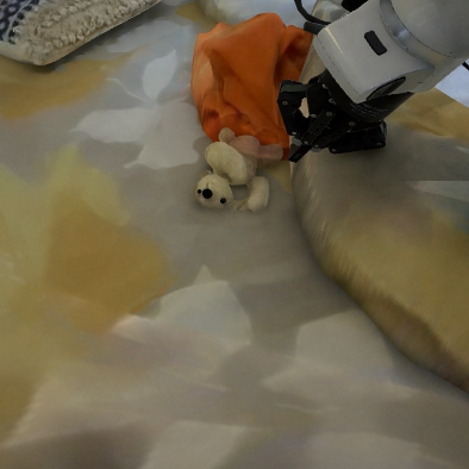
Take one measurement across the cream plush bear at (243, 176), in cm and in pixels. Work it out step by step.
True size ≈ 8.7 cm
Endpoints: (209, 165), (268, 184)
Size in the image = √((268 - 209)² + (184 - 165)²) = 62 px
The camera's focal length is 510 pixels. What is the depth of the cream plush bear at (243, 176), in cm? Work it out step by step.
Depth = focal length · true size / size in the image = 510 · 8.7 / 62 = 71.6 cm
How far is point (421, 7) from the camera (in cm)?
36.8
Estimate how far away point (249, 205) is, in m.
0.683
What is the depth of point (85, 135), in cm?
79.8
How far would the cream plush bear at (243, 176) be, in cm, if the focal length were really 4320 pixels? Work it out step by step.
Depth = focal length · true size / size in the image = 4320 · 8.7 / 62 = 606.2 cm
